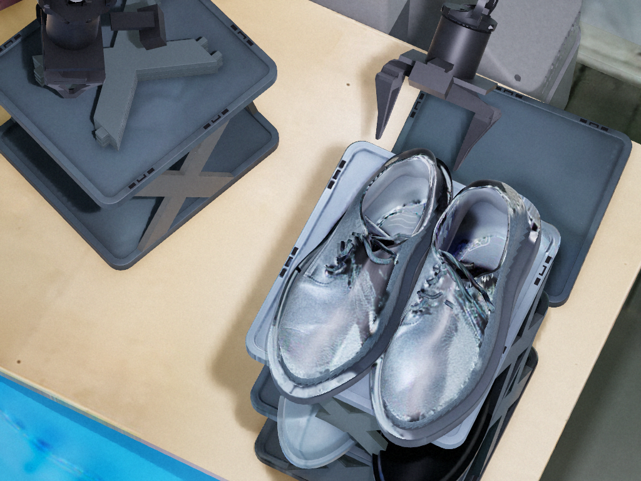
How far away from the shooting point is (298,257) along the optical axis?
244.8 centimetres

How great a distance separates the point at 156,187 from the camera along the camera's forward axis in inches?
106.59

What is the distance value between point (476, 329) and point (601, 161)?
23.10 inches

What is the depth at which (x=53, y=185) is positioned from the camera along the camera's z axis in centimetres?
285.4

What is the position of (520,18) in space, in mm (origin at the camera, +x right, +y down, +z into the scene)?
(285, -316, 3381)

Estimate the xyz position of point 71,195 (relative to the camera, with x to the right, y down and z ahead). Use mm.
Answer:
(-299, -54, 2849)

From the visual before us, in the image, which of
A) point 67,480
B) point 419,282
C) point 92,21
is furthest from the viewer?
point 67,480

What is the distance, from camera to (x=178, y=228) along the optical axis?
9.319 ft

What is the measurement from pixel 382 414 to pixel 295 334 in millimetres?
118

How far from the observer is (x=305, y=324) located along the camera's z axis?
235.6 centimetres

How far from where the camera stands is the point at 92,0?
2.509 m

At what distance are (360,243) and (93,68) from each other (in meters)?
0.431

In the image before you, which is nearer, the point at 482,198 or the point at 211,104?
the point at 482,198

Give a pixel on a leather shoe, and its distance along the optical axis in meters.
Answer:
[346,279], 2.355 meters

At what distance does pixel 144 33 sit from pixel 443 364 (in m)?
0.554

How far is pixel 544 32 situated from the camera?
339.8 centimetres

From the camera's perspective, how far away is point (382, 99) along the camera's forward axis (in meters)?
2.576
